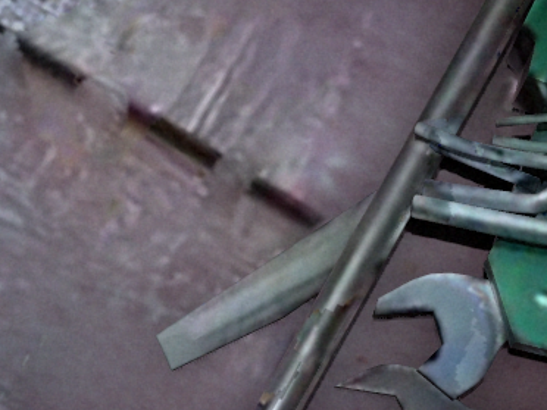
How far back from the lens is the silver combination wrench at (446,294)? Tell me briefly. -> 16.1 inches or so.
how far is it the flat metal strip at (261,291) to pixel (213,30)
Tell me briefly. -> About 2.6 inches, straight-line.
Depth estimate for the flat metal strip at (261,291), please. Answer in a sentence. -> Its depth is about 16.2 inches.
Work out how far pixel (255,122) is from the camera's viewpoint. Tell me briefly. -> Depth: 16.7 inches.
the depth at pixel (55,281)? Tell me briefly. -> Around 16.3 inches.
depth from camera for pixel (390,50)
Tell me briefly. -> Looks like 16.8 inches.
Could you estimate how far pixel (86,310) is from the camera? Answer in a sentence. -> Its depth is about 16.3 inches.
